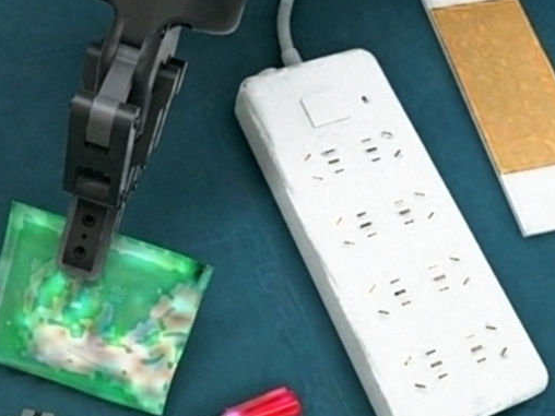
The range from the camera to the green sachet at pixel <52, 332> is 0.425m.
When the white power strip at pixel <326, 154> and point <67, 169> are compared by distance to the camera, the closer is point <67, 169>.
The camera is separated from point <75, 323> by 0.422m.
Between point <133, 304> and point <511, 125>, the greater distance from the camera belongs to point <511, 125>.
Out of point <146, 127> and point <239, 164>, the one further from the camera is point <239, 164>.
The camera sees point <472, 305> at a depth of 0.483m.
